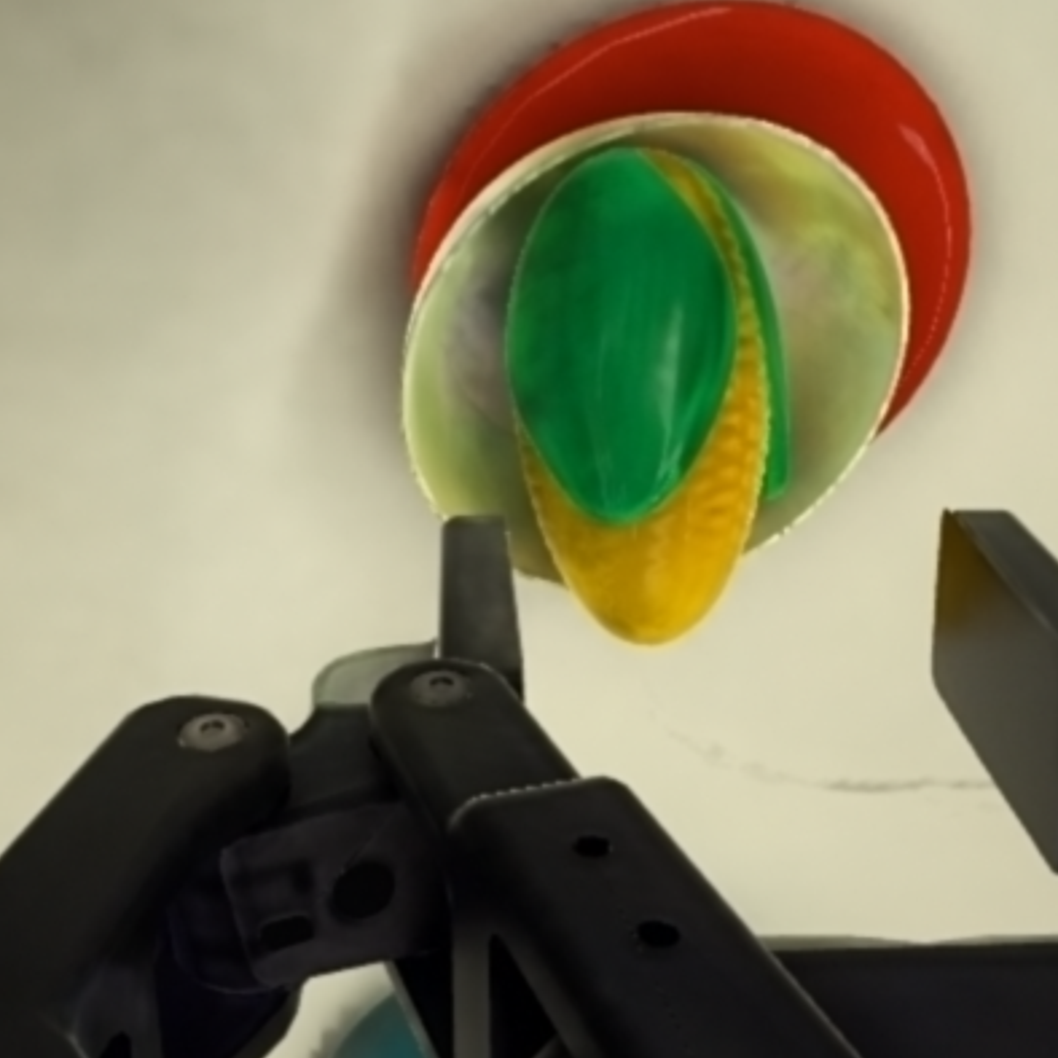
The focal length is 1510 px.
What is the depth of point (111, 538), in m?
0.281
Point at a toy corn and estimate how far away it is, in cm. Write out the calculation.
Location: (610, 323)
Edges: (610, 150), (690, 630)
Span in the image = sqrt((690 - 610)**2 + (630 - 150)**2) = 487 px
Physical span ~ 7.4 cm
Distance from the camera = focal length * physical span / span in the image = 1510 * 7.4 / 487 = 22.9 cm
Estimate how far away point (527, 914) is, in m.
0.090
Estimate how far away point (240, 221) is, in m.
0.255
